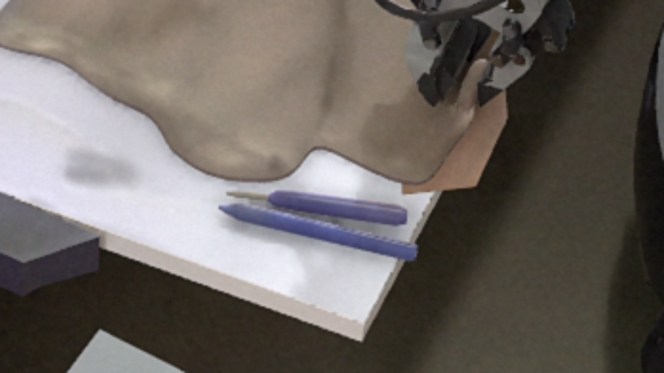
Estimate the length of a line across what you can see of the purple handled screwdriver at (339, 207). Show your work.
Actual size ≈ 9.5 cm
Edge pixels: (226, 192), (407, 216)
Apparent size = √((407 − 226)² + (216 − 192)²) = 183 px
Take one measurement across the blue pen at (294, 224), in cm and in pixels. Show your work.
Actual size ≈ 10.5 cm
Edge pixels: (219, 207), (416, 253)
Apparent size = √((416 − 219)² + (253 − 207)²) = 202 px
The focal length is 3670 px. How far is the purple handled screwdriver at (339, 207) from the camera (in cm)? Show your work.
Distance = focal length × actual size ÷ apparent size = 3670 × 9.5 ÷ 183 = 190.5 cm
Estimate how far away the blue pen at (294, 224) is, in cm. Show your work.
Distance = focal length × actual size ÷ apparent size = 3670 × 10.5 ÷ 202 = 190.8 cm
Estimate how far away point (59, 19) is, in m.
1.96
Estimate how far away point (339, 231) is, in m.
1.89
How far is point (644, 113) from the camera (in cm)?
267.1
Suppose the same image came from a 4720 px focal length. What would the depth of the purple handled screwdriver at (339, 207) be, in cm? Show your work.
Distance = focal length × actual size ÷ apparent size = 4720 × 9.5 ÷ 183 = 245.0 cm
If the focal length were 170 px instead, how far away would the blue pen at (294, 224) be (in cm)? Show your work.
Distance = focal length × actual size ÷ apparent size = 170 × 10.5 ÷ 202 = 8.8 cm
